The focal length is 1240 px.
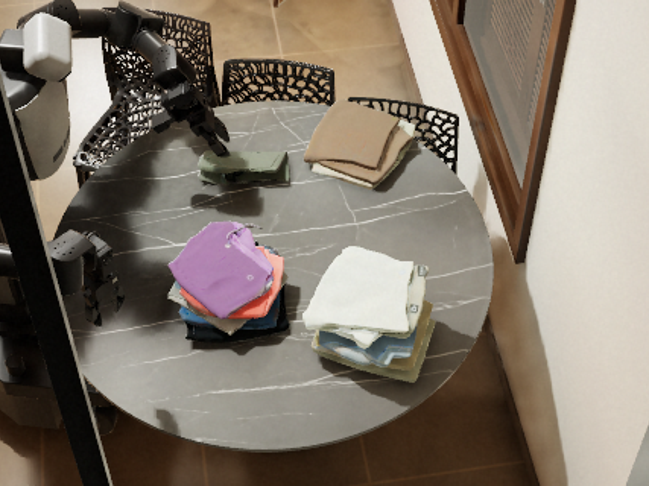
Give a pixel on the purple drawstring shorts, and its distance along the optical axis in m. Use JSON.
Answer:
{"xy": [225, 251], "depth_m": 3.375}

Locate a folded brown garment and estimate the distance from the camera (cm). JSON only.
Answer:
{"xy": [348, 134], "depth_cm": 375.7}

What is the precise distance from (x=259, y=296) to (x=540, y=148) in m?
0.847

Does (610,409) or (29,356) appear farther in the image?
(29,356)

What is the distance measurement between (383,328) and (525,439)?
101.6 centimetres

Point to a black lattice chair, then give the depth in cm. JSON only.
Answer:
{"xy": [113, 79], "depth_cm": 438.2}

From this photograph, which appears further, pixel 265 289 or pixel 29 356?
pixel 29 356

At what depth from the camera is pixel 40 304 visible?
1967 mm

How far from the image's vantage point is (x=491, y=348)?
166.53 inches

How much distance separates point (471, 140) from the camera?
13.696 ft

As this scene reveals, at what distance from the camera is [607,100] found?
2.797 m

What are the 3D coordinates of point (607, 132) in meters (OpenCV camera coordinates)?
(0.644, -0.251, 2.824)

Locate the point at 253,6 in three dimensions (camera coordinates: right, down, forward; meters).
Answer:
(-0.310, -1.027, 5.404)

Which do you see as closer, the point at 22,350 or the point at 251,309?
the point at 251,309

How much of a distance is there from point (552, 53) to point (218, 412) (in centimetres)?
123.7

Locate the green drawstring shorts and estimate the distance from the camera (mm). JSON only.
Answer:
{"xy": [246, 163], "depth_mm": 3682}

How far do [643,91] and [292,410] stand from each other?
122.5 cm

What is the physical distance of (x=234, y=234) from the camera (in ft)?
11.178

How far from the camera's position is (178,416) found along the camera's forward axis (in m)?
3.185

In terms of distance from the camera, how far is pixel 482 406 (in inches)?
161.36

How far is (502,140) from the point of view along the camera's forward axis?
12.559 feet

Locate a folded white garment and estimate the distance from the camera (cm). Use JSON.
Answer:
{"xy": [344, 306], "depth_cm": 322.9}
